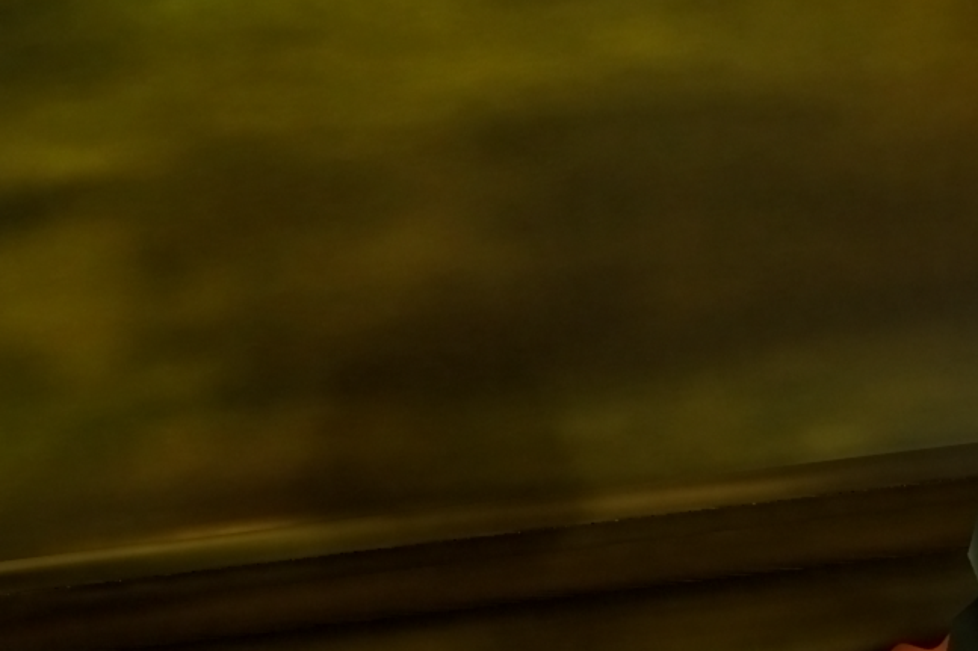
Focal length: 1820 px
Is the spot at pixel column 555, row 8 left or right of the gripper, and by how much?
Answer: 1.3 centimeters right
Estimate the camera's range to the spot at pixel column 555, row 8.
Answer: approx. 16.6 centimeters
